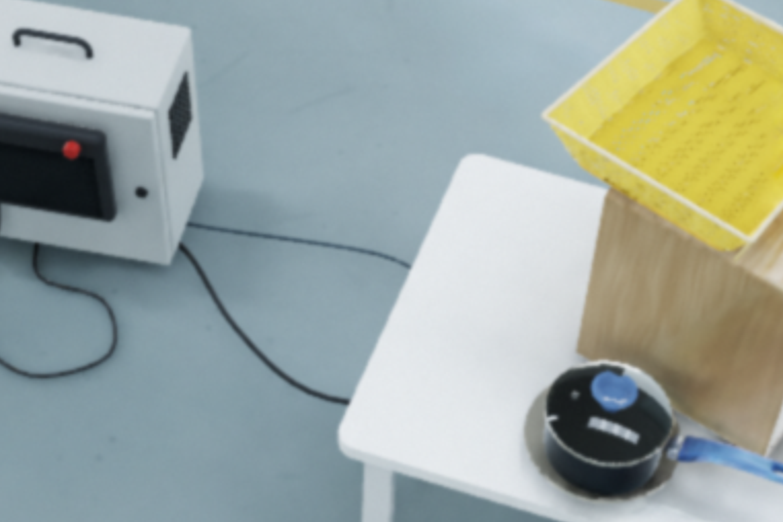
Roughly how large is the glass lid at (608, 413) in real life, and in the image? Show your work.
Real size ~ 17.1 cm
Opposite edges: (545, 413), (672, 413)
Size in pixels = 672 - 545 = 127 px
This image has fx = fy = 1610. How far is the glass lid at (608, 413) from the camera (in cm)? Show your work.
Depth = focal length * real size / size in pixels = 1610 * 17.1 / 127 = 216.8 cm
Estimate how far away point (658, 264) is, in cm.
210.8
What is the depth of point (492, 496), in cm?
219.0
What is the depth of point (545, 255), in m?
2.445
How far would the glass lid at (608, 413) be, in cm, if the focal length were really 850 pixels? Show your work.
Depth = focal length * real size / size in pixels = 850 * 17.1 / 127 = 114.4 cm
